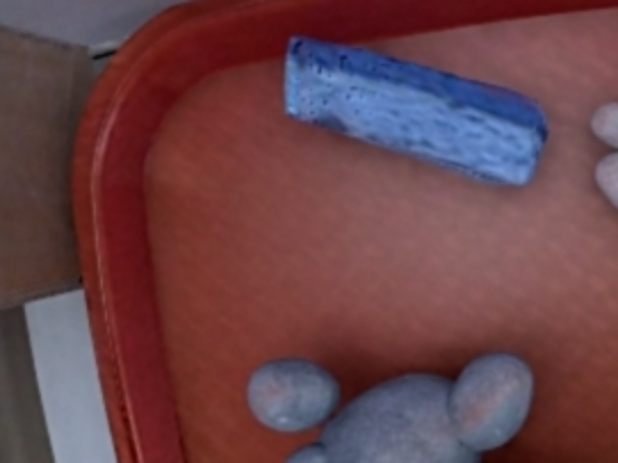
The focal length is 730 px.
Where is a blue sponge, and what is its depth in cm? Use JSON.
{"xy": [436, 117], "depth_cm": 16.8}
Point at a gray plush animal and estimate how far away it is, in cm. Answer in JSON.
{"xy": [386, 448], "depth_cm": 15.5}
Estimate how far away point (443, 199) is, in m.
0.20
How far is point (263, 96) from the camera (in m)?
0.20
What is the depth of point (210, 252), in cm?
21.2
